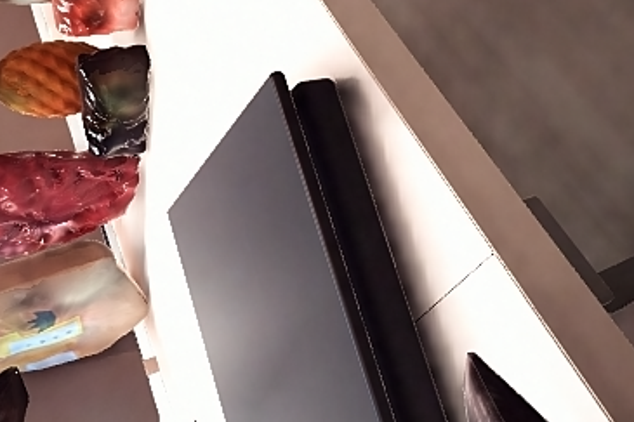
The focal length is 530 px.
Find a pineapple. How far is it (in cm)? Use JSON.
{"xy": [40, 70], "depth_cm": 49.8}
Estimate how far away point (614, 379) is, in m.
0.144
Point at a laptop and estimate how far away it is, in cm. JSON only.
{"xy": [317, 309], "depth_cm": 19.4}
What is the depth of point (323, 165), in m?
0.200
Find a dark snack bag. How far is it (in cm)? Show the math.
Pixel: (113, 108)
Edge pixels: (81, 105), (148, 97)
Apparent size = √((148 − 81)² + (105 − 97)²) = 67 px
Real size ≈ 5.6 cm
Depth = focal length × real size ÷ apparent size = 530 × 5.6 ÷ 67 = 44.3 cm
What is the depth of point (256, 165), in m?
0.216
